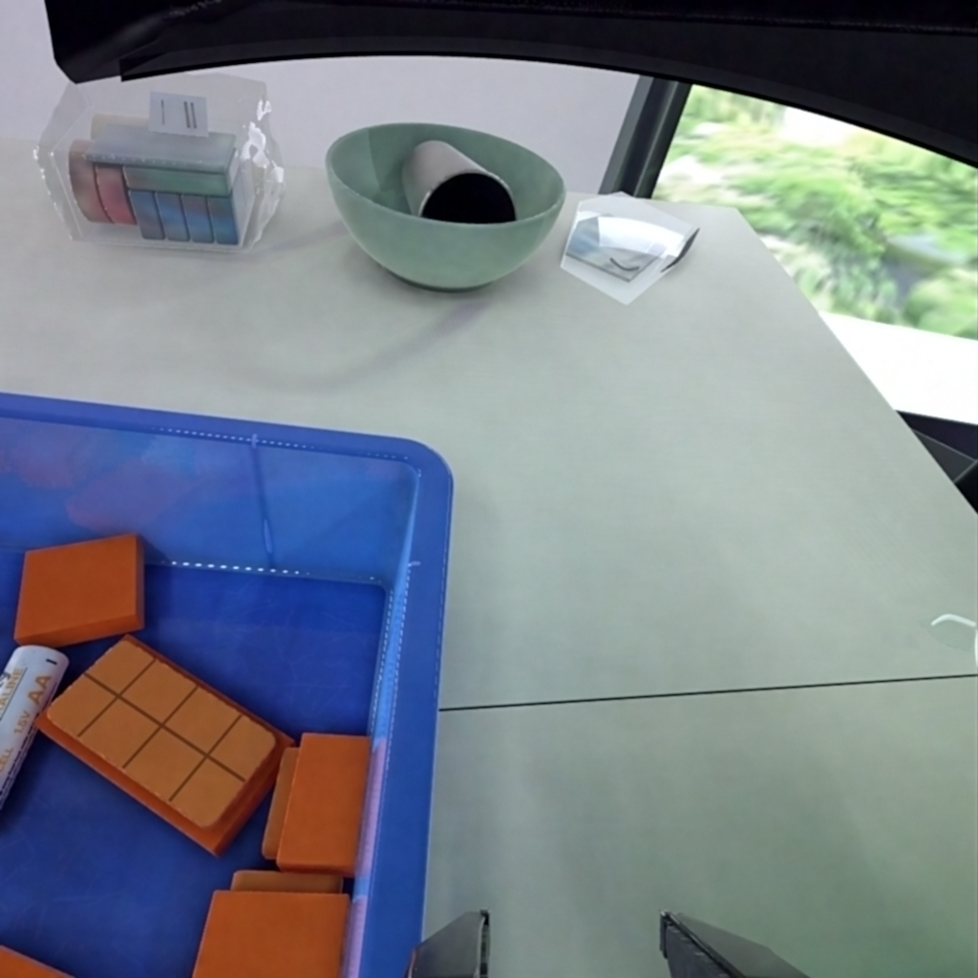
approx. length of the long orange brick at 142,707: 6 cm
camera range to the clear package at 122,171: 32 cm
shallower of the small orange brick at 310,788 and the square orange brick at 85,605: the small orange brick
